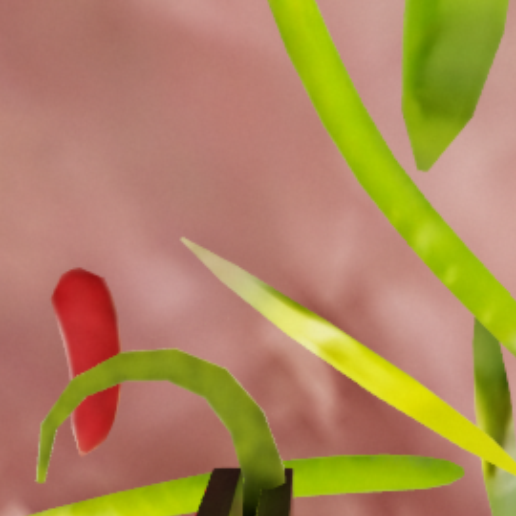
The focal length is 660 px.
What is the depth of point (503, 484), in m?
0.208
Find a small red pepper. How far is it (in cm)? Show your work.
Location: (94, 316)
Opposite edges: (59, 327), (116, 313)
Span in pixels = √((116 - 59)² + (327 - 313)²) = 59 px
Actual span ≈ 1.7 cm
Depth = focal length · actual span / span in pixels = 660 · 1.7 / 59 = 19.0 cm
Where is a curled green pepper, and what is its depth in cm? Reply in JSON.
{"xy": [255, 432], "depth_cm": 14.6}
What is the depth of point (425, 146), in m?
0.182
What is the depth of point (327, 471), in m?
0.212
